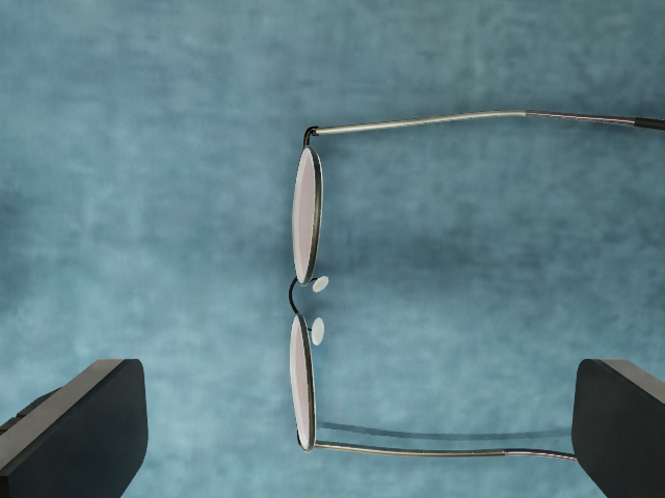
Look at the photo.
<question>Let me know the depth of the eyeglasses at <306, 257>. (Unit: centimetres) Digits only.</question>
<answer>16.5</answer>
<question>Estimate depth: the spot at pixel <569, 167>. (Unit: centimetres) Digits only.</question>
<answer>19.9</answer>
<question>From where this photo was taken, how far away is the spot at pixel <4, 443>? (Unit: centimetres) Digits only.</question>
<answer>5.8</answer>
<question>Kindly provide the distance between the spot at pixel <569, 167> and the eyeglasses at <306, 257>. (Unit: centimetres) Digits only.</question>
<answer>12.5</answer>
<question>Say whether the spot at pixel <349, 321> is located less than 10 cm from the camera that shot this. Answer yes or no.</question>
<answer>No</answer>
